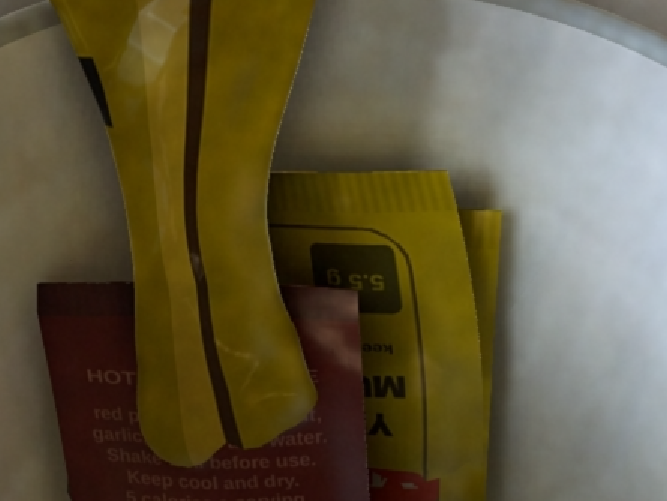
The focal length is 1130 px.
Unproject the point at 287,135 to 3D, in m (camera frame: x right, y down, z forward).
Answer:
(-0.005, -0.013, 0.129)

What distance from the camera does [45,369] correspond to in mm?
129

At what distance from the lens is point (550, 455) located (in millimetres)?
139

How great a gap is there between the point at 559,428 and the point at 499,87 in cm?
4.2

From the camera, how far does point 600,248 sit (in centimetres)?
12.4

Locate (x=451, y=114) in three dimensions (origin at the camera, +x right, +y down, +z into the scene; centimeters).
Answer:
(1.3, -1.5, 12.6)

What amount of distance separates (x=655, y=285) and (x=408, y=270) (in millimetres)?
26

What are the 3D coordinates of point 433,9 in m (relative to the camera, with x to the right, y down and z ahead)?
(0.011, -0.025, 0.120)

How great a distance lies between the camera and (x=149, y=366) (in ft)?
0.405

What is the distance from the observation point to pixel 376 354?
5.26 inches

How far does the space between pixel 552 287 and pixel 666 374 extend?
0.017m

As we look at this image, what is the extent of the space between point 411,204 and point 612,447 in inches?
1.39

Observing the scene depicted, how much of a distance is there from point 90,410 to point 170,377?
0.013 meters

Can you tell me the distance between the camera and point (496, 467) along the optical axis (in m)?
0.147

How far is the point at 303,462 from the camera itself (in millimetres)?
130

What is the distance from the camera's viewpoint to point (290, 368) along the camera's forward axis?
123 mm

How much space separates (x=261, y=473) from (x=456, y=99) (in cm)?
4.8

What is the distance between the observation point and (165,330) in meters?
0.120
